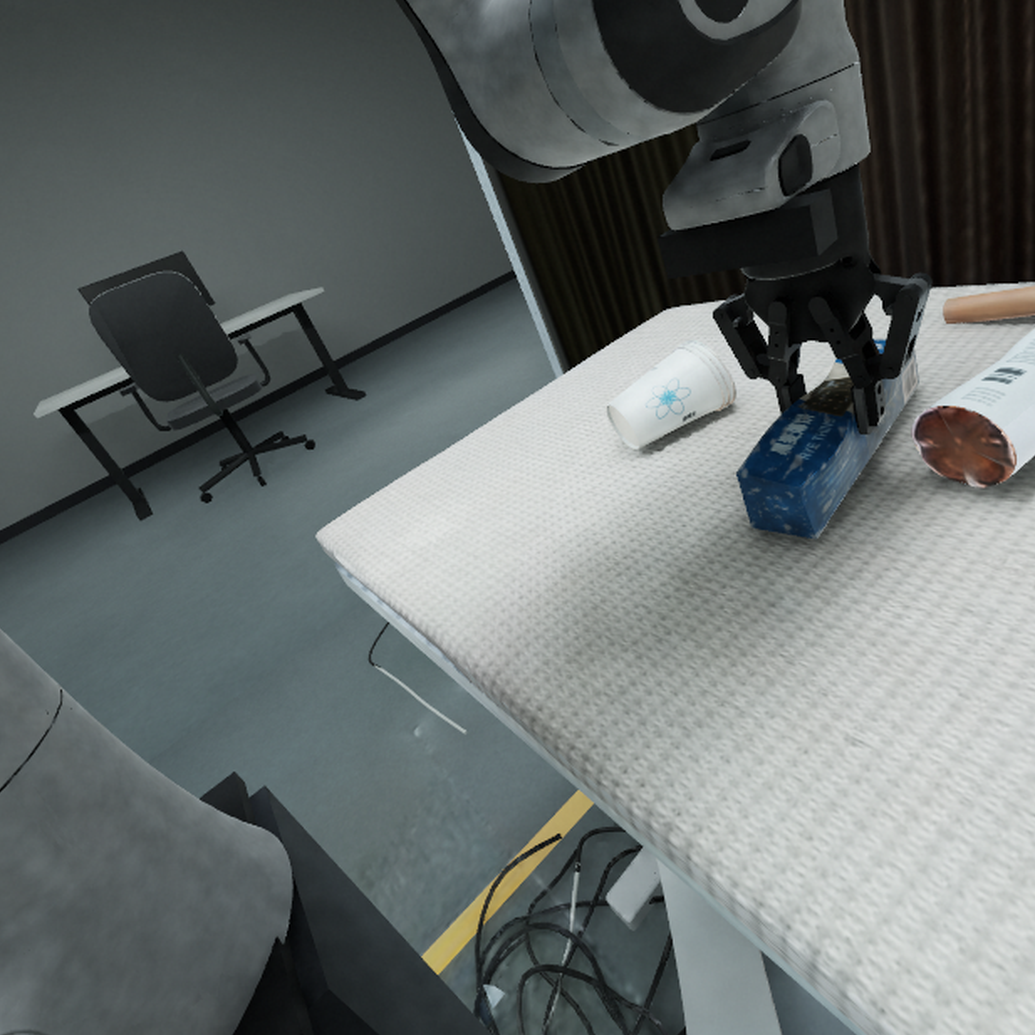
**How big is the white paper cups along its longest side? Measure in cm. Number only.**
11.8

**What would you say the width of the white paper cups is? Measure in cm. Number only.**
5.9

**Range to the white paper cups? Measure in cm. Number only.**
53.5

